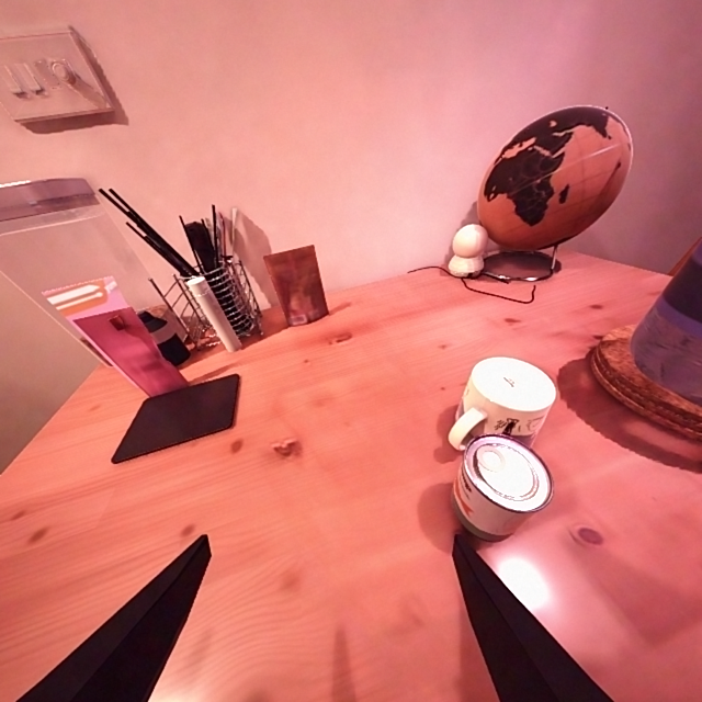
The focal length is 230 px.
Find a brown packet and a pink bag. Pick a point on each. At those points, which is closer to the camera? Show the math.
Brown packet: at (303, 309), depth ≈ 50.1 cm
Pink bag: at (124, 329), depth ≈ 33.3 cm
Depths: 33.3 < 50.1
Closer: pink bag
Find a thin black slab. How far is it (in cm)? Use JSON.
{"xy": [181, 411], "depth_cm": 36.2}
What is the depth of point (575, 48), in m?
0.479
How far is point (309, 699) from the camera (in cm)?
15.4
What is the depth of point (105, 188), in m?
0.413
